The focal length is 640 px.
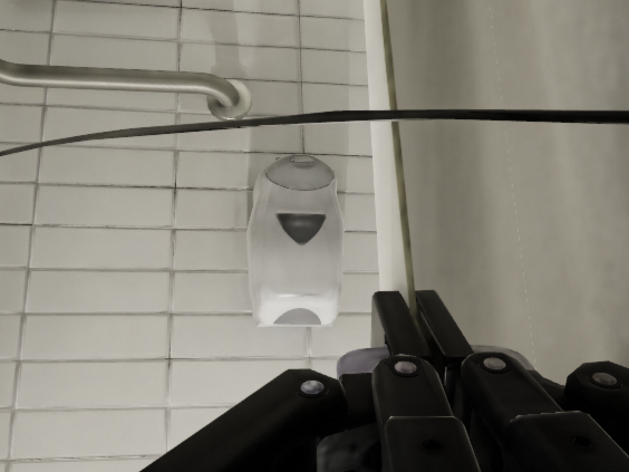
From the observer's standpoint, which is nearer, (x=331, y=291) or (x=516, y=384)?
(x=516, y=384)

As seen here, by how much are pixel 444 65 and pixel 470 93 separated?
0.021 meters

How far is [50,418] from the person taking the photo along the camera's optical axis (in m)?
0.966

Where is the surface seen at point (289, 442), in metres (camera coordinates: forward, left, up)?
(0.103, 0.004, -0.034)

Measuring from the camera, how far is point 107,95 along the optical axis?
1.142 metres

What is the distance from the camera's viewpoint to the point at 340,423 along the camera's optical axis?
11.2cm

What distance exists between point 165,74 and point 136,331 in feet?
1.441

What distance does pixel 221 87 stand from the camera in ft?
3.658

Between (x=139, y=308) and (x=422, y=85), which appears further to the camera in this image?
(x=139, y=308)

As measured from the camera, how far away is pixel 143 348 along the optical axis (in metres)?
1.020

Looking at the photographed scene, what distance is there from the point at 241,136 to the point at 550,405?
3.570 feet

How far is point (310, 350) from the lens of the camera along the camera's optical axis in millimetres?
1064

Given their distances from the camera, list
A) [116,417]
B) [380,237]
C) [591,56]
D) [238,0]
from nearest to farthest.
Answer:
[591,56], [380,237], [116,417], [238,0]

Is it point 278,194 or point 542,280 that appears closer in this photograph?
point 542,280

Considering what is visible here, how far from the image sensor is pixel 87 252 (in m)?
1.051

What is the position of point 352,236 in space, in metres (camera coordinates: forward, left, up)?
(1.138, -0.069, 0.000)

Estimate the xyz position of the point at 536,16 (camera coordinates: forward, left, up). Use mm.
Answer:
(191, -66, 65)

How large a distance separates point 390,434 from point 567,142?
11.0cm

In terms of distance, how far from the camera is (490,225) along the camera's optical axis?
23.9cm

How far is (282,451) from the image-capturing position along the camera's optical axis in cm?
10.2

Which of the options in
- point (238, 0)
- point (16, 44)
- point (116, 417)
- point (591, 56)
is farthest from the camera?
point (238, 0)

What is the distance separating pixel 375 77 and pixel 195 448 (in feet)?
0.413

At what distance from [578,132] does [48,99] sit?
1.121 metres
